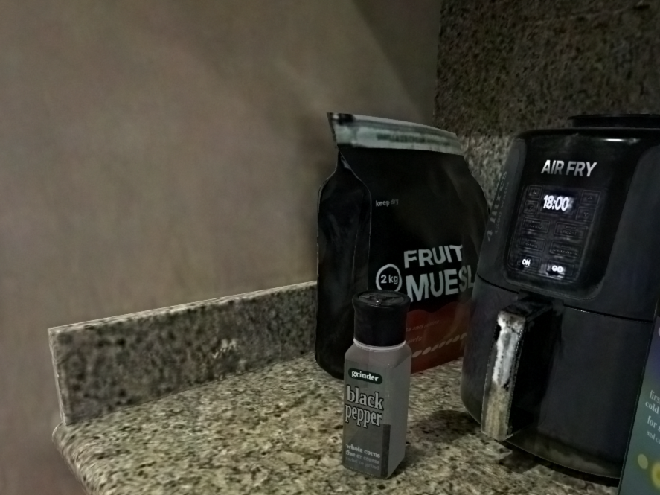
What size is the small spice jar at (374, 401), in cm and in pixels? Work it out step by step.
Physical size ≈ 17.6 cm
Edges: (370, 476), (382, 289)
Apparent size = √((382 − 370)² + (476 − 289)²) = 187 px
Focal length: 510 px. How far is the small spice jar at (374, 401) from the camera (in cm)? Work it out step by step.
Depth = focal length × physical size / apparent size = 510 × 17.6 / 187 = 48.0 cm
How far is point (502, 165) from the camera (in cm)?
78.9
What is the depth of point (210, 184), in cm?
61.9
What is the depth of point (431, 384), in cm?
69.0
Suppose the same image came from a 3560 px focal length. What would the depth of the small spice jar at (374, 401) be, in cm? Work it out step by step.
Depth = focal length × physical size / apparent size = 3560 × 17.6 / 187 = 335.1 cm
